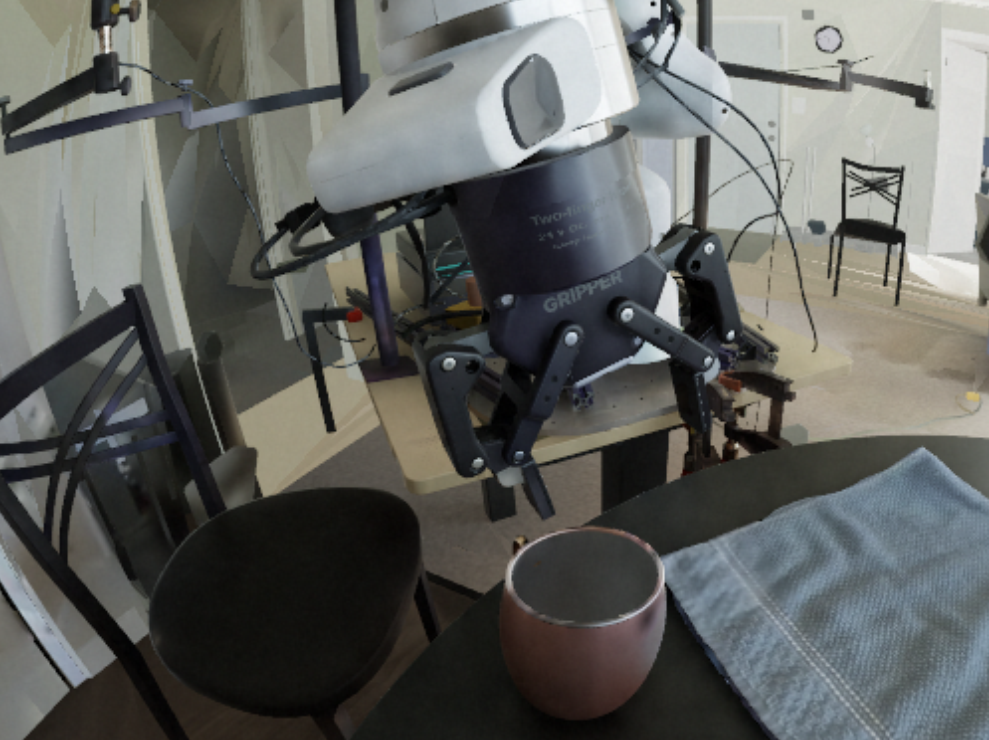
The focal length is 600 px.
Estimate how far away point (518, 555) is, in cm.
33.1
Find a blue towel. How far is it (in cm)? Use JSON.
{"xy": [952, 687], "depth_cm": 31.0}
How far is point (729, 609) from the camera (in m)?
0.40
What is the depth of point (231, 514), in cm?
96.3
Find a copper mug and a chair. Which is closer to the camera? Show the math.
Copper mug: at (592, 639), depth ~ 28.4 cm
Chair: at (341, 557), depth ~ 87.8 cm
Depths: 28.4 < 87.8
Closer: copper mug
